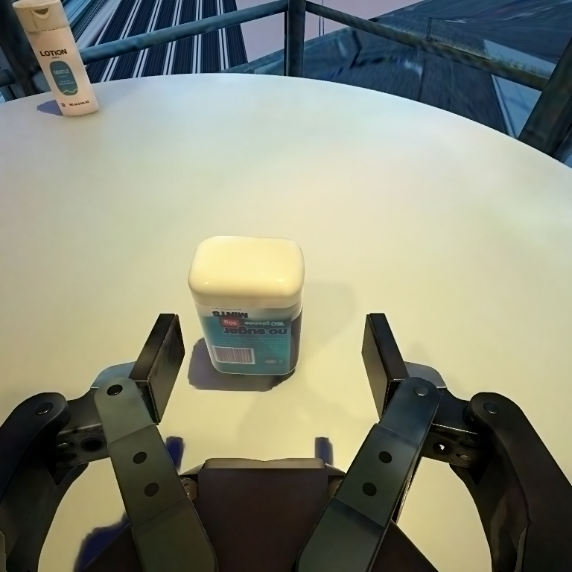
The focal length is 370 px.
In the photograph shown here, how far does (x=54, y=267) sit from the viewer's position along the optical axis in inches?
12.17

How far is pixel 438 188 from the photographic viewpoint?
387mm

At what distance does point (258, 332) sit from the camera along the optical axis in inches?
8.00

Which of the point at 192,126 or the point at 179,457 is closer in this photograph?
the point at 179,457

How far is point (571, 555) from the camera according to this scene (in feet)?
0.237

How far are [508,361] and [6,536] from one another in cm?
28.0

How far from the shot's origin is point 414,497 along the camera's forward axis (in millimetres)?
204

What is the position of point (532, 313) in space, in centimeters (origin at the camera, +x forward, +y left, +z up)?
(28.5, -19.0, -2.2)

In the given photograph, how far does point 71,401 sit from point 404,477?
9.7 centimetres

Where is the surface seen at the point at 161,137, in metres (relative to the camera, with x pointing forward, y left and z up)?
(0.446, 0.149, 0.179)

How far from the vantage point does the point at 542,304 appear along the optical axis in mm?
291

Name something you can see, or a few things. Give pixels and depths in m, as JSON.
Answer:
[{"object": "white lotion bottle", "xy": [56, 62], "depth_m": 0.426}, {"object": "blue mint box", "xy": [239, 331], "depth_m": 0.203}]

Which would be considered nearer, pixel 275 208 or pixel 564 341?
pixel 564 341

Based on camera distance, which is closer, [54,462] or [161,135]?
[54,462]

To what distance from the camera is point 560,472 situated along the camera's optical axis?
0.285ft

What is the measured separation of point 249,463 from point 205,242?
126 mm

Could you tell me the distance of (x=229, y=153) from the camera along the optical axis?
42.4 cm
